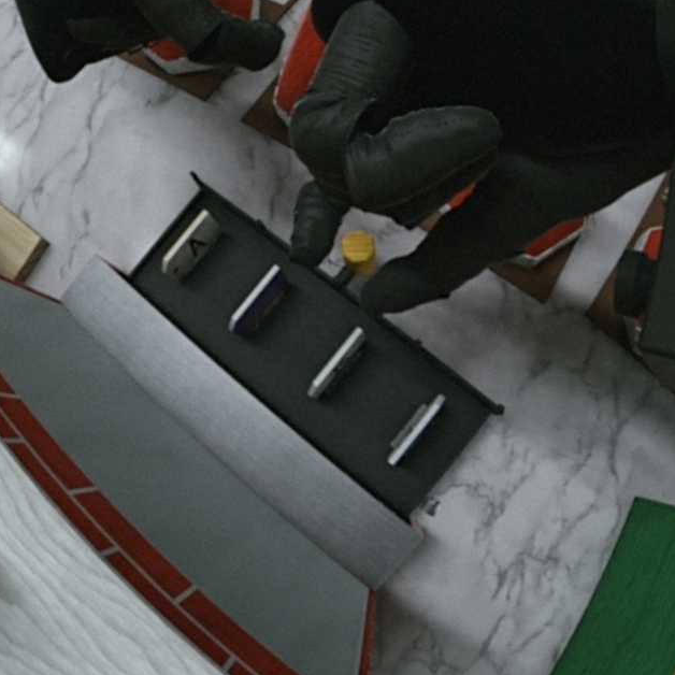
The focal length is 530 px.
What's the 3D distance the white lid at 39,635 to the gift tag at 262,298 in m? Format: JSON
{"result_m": 0.242}

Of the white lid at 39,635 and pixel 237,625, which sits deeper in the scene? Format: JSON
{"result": "pixel 237,625"}

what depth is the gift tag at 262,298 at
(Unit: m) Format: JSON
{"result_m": 0.325}

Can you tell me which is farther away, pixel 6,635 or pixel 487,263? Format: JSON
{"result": "pixel 487,263"}

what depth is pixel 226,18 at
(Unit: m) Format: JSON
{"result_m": 0.176}

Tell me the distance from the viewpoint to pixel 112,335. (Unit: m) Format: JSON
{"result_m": 0.311}

